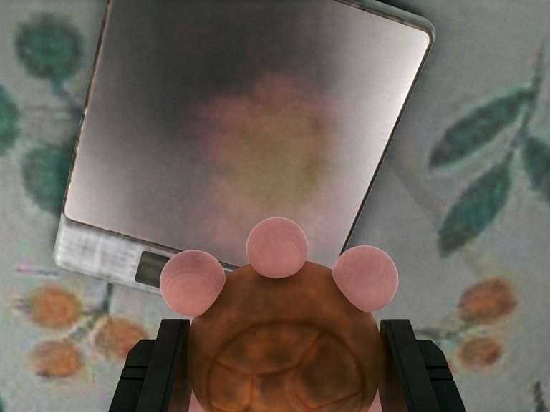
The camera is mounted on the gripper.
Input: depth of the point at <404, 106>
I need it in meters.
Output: ~0.208 m
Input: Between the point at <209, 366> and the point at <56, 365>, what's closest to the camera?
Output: the point at <209, 366>
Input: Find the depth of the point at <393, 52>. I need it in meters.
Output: ~0.200 m
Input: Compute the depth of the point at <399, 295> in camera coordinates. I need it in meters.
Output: ~0.256 m
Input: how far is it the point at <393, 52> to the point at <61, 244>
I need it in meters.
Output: ~0.135 m
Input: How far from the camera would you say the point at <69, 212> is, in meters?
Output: ~0.222 m
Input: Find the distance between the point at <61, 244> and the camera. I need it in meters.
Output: ~0.235 m
